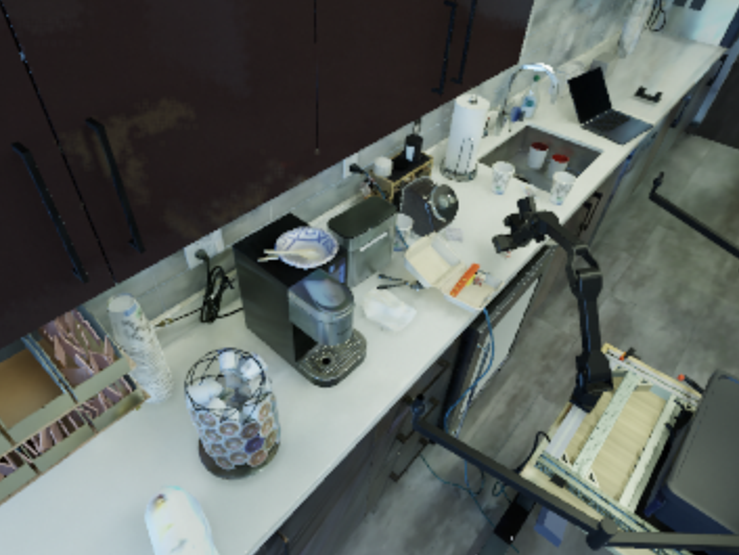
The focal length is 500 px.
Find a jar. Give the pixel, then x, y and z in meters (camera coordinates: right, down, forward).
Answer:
(419, 206), at (0.179, -0.255, 1.757)

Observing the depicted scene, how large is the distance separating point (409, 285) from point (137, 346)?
2.831ft

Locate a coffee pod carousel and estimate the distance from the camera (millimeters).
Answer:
[222, 428], 1035 millimeters

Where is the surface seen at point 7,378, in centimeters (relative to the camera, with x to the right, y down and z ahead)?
(-74.3, 20.6, 101.6)

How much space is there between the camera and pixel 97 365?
103.8 cm

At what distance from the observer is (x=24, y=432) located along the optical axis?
36.18 inches

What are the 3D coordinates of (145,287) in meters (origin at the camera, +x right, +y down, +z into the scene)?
(-0.588, 0.027, 1.295)

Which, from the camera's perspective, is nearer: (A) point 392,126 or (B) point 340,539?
(A) point 392,126

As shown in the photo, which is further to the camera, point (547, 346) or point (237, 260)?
point (547, 346)

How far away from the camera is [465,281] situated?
1654mm

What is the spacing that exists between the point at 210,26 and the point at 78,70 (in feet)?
0.647

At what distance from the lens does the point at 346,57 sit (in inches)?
37.50

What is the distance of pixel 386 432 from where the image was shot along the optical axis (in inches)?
60.01

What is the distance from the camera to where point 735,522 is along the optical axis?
109.7 cm

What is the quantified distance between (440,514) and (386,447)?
0.595 metres

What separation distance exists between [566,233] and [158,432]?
4.043 ft

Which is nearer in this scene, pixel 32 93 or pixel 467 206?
pixel 32 93

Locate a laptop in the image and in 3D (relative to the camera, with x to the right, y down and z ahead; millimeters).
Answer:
(591, 97), at (1185, -963, 2626)

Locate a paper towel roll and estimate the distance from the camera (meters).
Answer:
(465,118), 1.963 meters

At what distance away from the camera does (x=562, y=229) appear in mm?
1464

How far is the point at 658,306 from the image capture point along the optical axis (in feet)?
9.488

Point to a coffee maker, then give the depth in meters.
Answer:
(304, 315), 1.174 meters
